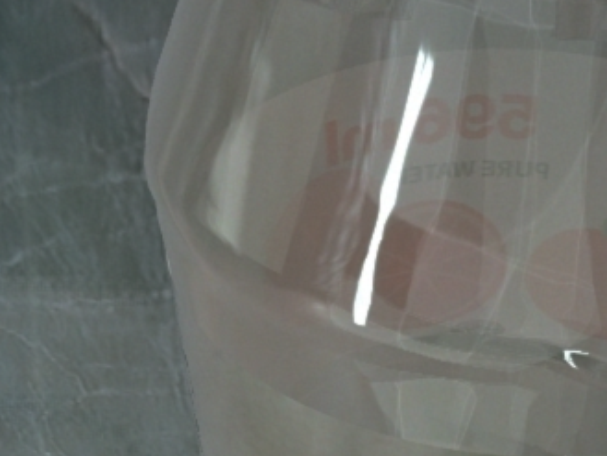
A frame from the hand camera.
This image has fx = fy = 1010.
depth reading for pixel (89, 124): 14 centimeters.
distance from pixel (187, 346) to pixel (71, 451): 10 centimeters.
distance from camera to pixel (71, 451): 18 centimeters.
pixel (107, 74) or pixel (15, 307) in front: Pixel (107, 74).
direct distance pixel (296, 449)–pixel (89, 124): 7 centimeters.
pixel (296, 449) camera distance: 8 centimeters.
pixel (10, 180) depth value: 15 centimeters.
